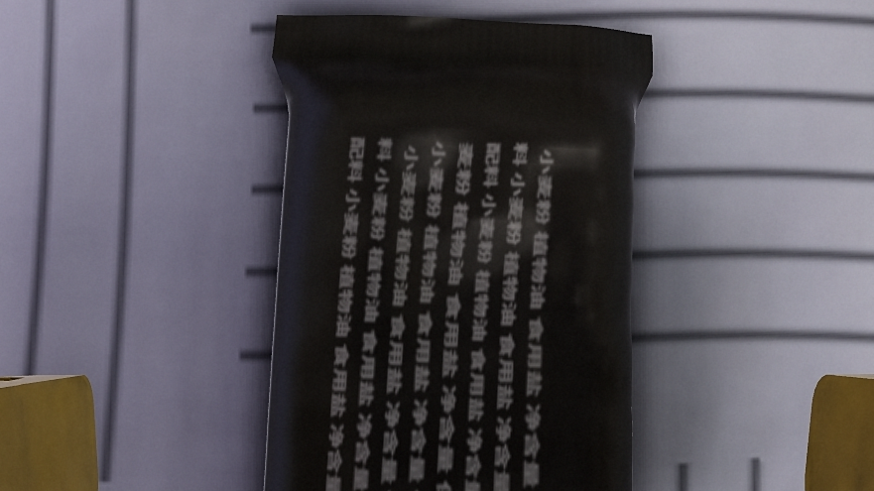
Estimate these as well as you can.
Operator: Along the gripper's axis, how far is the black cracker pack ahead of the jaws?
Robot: Still 0.053 meters.
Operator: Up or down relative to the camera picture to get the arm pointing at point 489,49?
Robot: Shift up.
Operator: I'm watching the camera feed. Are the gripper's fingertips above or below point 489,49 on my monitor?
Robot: The gripper's fingertips appear below point 489,49 in the shot.
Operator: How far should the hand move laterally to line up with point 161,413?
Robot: From here, 0.040 meters to the left.
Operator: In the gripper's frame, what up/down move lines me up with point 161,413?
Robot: Move 0.027 meters down.
